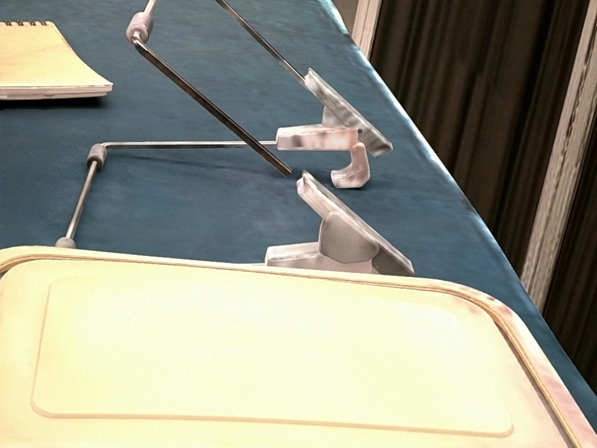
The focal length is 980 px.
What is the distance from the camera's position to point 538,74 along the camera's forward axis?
1163mm

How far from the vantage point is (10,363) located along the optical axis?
0.258 m

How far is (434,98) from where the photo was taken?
1415 mm

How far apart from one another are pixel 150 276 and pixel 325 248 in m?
0.118

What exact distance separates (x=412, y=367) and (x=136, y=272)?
0.091 metres

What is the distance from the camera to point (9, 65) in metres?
0.629

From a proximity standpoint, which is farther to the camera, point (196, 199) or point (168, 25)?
point (168, 25)

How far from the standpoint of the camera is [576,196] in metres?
1.106

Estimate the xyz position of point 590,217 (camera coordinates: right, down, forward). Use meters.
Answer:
(0.319, -0.007, 1.068)

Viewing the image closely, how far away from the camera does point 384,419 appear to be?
0.850 ft

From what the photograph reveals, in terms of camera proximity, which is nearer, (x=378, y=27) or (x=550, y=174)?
(x=550, y=174)

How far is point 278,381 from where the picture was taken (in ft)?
0.867

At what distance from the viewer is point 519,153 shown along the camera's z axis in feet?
3.970

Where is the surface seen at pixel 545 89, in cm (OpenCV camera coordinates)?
(29.0, -15.8, 114.9)

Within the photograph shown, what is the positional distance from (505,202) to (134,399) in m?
1.049

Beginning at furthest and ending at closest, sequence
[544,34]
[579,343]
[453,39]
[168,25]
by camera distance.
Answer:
[453,39]
[544,34]
[579,343]
[168,25]

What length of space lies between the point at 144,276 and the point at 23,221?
174mm
